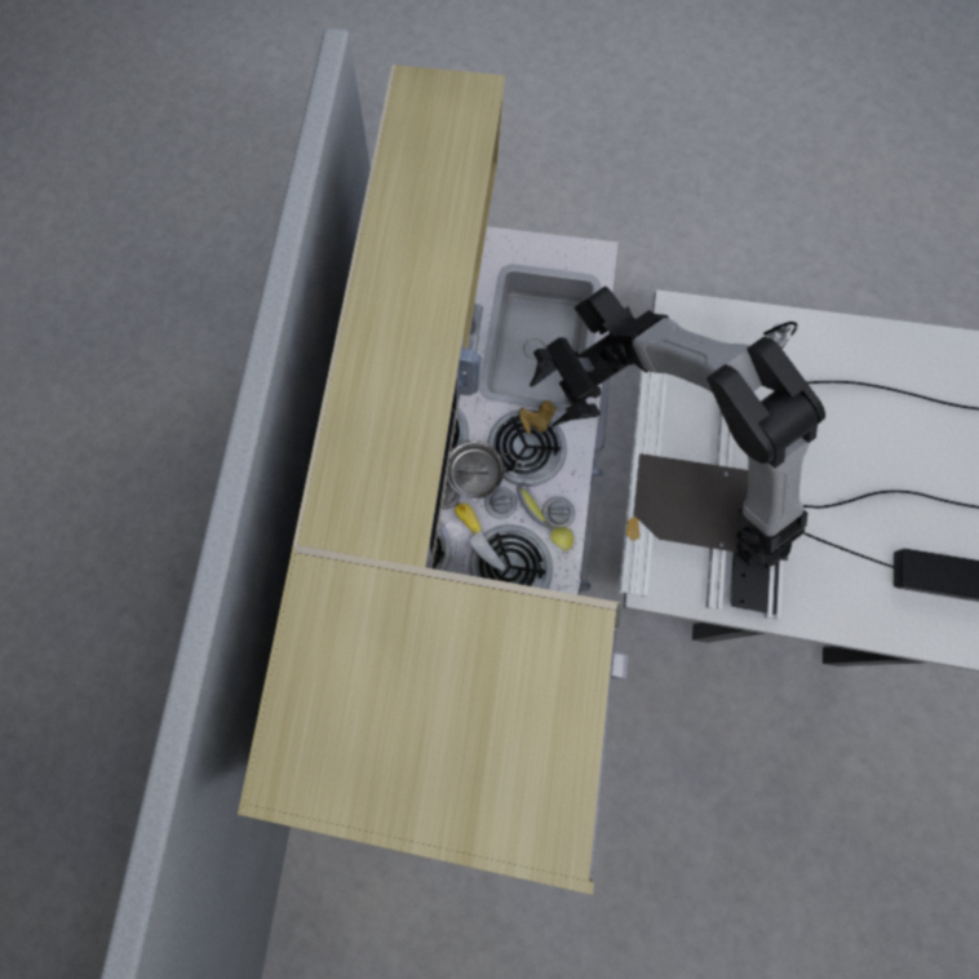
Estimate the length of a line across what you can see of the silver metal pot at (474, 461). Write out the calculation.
Physical size: about 9.6 cm
Opposite edges: (469, 498), (489, 445)
Size in the image = sqrt((489 - 469)^2 + (498 - 445)^2) = 57 px
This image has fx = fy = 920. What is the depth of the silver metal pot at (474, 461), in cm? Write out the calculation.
Depth = focal length * physical size / size in the image = 920 * 9.6 / 57 = 154.9 cm
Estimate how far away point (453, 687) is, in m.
1.03
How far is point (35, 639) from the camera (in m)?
2.15
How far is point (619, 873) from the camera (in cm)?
187.7
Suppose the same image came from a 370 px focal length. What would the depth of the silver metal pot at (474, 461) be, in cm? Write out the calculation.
Depth = focal length * physical size / size in the image = 370 * 9.6 / 57 = 62.3 cm
